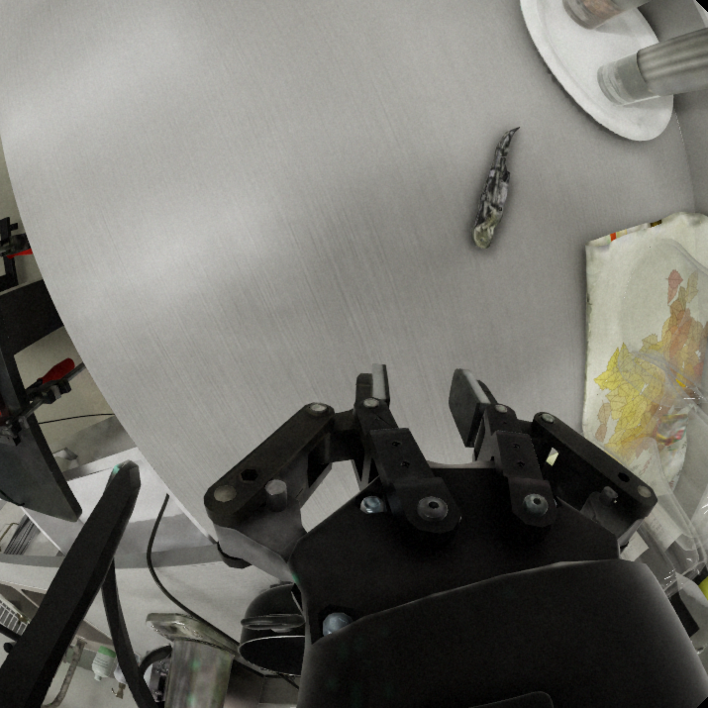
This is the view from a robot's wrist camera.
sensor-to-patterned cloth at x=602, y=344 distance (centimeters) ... 32
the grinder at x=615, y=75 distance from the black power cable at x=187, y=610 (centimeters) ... 92
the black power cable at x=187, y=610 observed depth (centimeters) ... 43
